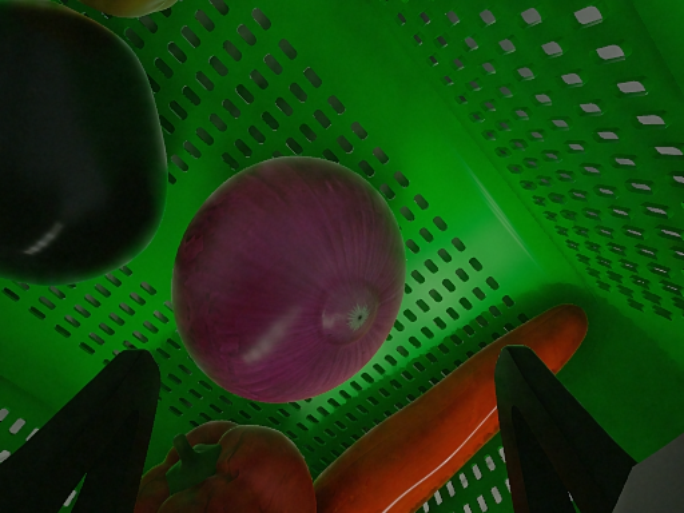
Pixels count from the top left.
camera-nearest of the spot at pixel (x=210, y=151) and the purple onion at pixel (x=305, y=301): The purple onion at pixel (x=305, y=301)
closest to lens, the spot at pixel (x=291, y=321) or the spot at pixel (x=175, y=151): The spot at pixel (x=291, y=321)
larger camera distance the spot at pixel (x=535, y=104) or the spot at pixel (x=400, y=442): The spot at pixel (x=400, y=442)
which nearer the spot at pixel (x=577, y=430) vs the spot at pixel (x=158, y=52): The spot at pixel (x=577, y=430)
